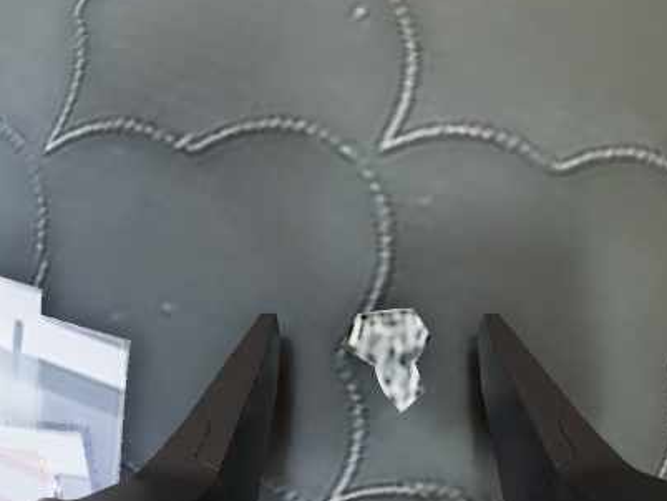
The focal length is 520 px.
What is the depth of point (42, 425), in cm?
15.5
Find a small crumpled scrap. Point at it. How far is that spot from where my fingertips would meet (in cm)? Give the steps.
Where the fingertips would meet: pixel (379, 326), depth: about 13.7 cm
Small crumpled scrap: pixel (387, 334), depth: about 14.7 cm
Ahead = object depth - fingertip depth = 14.7 - 13.7 = 1.0 cm
Right of the fingertips: about 0.3 cm
Down from the fingertips: about 0.4 cm
Distance = sqrt(ahead^2 + right^2 + down^2) = sqrt(1.0^2 + 0.3^2 + 0.4^2) = 1.1 cm
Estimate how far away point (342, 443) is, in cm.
15.9
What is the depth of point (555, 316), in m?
0.155
